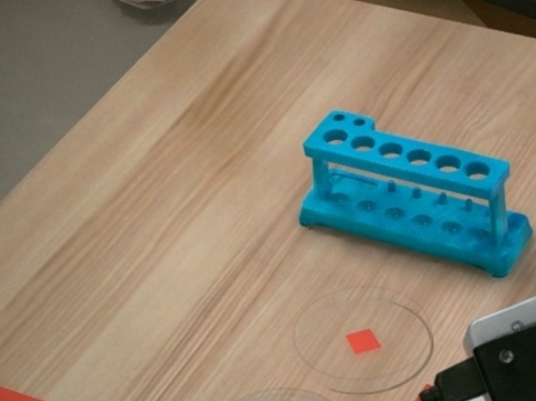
How wide do my fingers need to spread to hold the empty clear petri dish near (397,328), in feet? Answer in JSON. Answer: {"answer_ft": 0.3}
Checking: how far is the blue test tube rack near (443,229) from my camera right now, in feet? Answer in JSON. Answer: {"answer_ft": 4.2}
i need the depth for the empty clear petri dish near (397,328)
Use feet. Answer in JSON. Answer: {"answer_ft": 4.0}
